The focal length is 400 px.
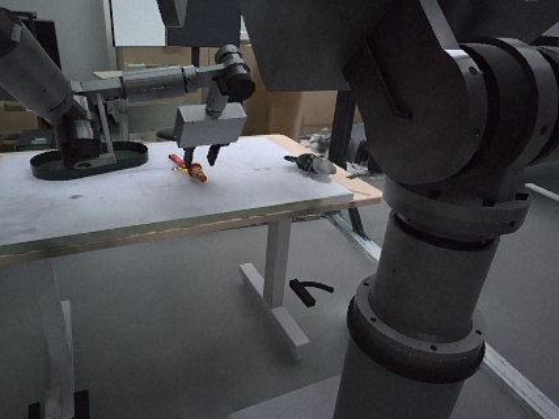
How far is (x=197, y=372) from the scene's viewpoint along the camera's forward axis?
121.8 cm

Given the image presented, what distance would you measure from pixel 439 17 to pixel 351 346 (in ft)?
1.123

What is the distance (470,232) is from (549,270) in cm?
198.5

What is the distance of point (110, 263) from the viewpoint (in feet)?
5.528

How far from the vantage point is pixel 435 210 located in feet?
1.094

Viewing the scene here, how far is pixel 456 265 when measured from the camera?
1.176 feet

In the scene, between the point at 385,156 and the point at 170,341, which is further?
the point at 170,341

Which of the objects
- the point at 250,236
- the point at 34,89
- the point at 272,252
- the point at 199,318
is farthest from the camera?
the point at 250,236

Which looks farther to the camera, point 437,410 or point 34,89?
point 34,89

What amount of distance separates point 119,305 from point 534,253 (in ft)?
6.574

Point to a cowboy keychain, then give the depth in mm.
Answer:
(197, 168), 966 mm

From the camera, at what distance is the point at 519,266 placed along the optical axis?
77.05 inches

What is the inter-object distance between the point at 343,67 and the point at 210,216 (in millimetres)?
511

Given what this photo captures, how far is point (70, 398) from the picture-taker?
1.000 meters

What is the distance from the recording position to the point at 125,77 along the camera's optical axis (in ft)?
2.064

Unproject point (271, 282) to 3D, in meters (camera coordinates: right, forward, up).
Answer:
(-0.028, 1.347, -0.248)

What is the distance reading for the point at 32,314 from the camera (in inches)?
53.88

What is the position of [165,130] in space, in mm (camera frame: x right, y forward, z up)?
(-586, 1999, 406)
